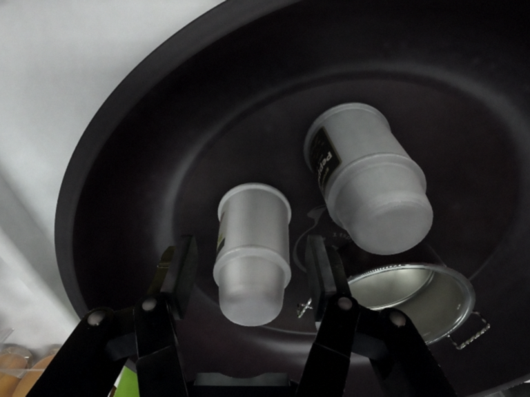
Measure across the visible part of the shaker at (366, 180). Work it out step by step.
True size ≈ 3.6 cm
Edges: (327, 208), (406, 153)
Size in the image = √((406 − 327)² + (208 − 153)²) = 96 px
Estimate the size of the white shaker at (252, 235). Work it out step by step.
True size ≈ 7.8 cm
Edges: (252, 182), (252, 326)
Size in the image = 326 − 182 = 144 px
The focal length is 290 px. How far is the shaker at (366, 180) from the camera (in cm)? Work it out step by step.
Depth = focal length × true size / size in the image = 290 × 3.6 / 96 = 10.9 cm
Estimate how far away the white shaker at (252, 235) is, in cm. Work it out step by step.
Depth = focal length × true size / size in the image = 290 × 7.8 / 144 = 15.7 cm
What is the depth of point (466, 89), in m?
0.141
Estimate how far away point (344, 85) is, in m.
0.140
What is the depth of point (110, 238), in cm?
16.1
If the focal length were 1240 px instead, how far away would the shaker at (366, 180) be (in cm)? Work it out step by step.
Depth = focal length × true size / size in the image = 1240 × 3.6 / 96 = 46.5 cm
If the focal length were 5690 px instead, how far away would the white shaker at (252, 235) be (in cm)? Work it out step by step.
Depth = focal length × true size / size in the image = 5690 × 7.8 / 144 = 308.2 cm
